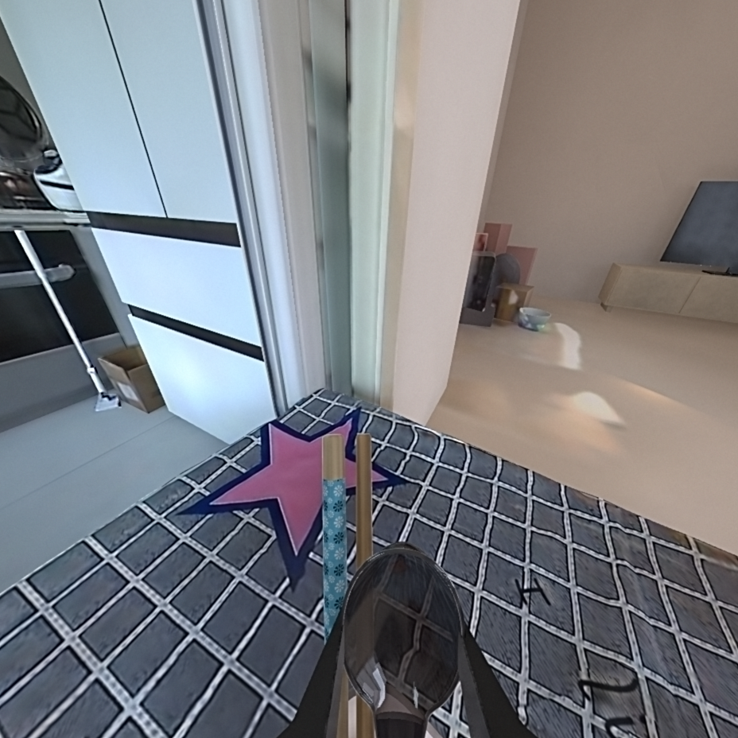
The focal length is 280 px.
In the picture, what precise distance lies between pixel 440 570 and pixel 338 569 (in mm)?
53

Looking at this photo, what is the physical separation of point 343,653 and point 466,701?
3.2 cm

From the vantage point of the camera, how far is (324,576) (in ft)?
0.342

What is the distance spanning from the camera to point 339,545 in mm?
104

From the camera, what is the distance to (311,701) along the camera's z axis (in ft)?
0.186

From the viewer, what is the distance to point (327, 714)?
5.4 centimetres

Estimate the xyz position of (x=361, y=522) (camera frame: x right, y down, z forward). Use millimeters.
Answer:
(-2, 62, 108)

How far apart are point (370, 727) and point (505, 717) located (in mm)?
82

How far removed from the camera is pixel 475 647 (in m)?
0.066

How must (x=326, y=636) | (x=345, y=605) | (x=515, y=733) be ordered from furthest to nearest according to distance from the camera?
(x=326, y=636)
(x=345, y=605)
(x=515, y=733)

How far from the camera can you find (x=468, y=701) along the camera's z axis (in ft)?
0.201

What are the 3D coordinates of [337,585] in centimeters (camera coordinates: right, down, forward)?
(-1.1, 8.2, 10.2)

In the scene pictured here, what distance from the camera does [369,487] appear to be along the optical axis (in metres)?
0.111

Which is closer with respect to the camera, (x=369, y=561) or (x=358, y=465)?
(x=369, y=561)

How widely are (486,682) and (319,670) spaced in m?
0.038

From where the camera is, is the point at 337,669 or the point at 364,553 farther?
the point at 364,553

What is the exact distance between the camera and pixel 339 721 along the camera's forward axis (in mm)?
96
